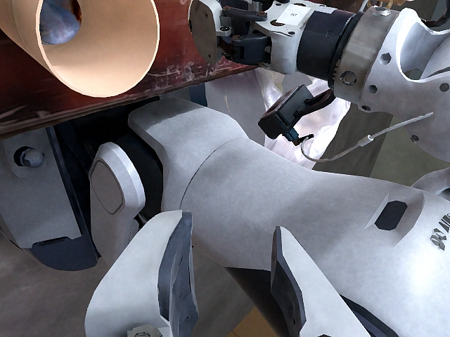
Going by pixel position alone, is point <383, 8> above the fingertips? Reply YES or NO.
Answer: YES.
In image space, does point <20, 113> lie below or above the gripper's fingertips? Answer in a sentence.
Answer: Point <20, 113> appears above the gripper's fingertips in the image.
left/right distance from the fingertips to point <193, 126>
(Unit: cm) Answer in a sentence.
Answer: To line the gripper up with point <193, 126>, it needs to move 5.8 centimeters to the left.
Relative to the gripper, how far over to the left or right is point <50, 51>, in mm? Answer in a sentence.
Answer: The left-right offset of point <50, 51> with respect to the end effector is 171 millimeters to the left.
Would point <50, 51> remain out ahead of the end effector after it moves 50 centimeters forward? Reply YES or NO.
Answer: NO
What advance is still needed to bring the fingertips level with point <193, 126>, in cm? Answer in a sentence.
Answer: In the gripper's forward direction, the gap from the tips to point <193, 126> measures 37.4 centimeters.
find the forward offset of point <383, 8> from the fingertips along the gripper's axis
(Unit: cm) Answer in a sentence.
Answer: The forward offset of point <383, 8> from the gripper's fingertips along the gripper's axis is 18.2 centimeters.
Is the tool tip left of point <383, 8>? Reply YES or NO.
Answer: YES
